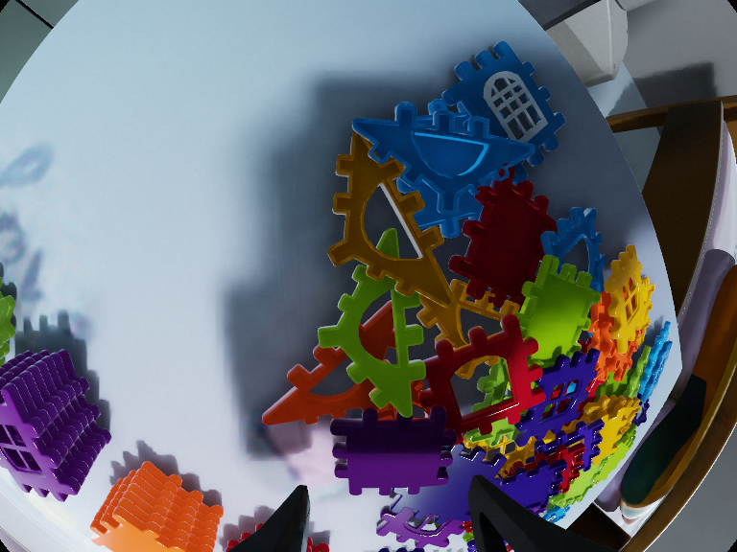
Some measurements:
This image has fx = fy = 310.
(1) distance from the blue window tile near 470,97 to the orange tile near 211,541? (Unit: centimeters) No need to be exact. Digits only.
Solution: 22
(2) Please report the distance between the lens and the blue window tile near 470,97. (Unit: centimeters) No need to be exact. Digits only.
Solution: 10
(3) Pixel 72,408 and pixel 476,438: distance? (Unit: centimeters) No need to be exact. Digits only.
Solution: 19
